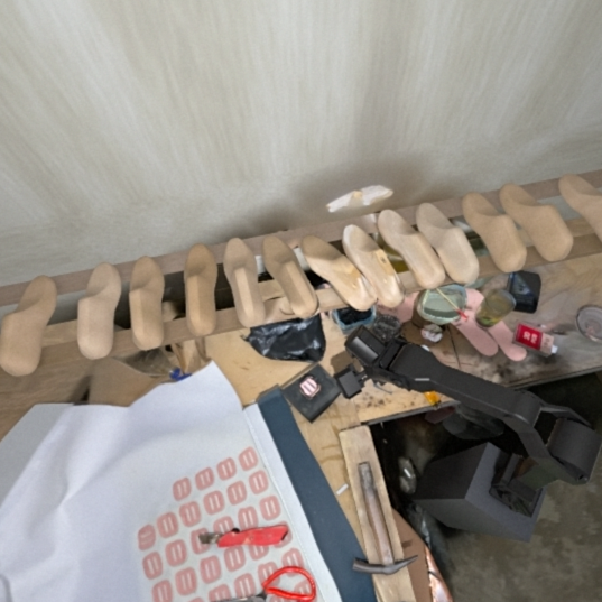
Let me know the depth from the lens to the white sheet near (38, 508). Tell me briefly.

I'd say 0.851 m.

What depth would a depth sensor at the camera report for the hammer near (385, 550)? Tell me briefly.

Roughly 0.768 m.

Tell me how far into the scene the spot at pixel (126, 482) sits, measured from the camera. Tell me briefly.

The camera is 0.869 m from the spot at pixel (126, 482).

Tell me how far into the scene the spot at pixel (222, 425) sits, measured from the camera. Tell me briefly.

Approximately 0.917 m.

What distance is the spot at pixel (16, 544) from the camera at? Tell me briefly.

The depth is 0.815 m.

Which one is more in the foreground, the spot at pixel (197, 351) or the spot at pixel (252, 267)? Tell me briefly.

The spot at pixel (252, 267).

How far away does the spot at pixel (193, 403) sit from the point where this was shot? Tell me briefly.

Looks like 0.930 m.

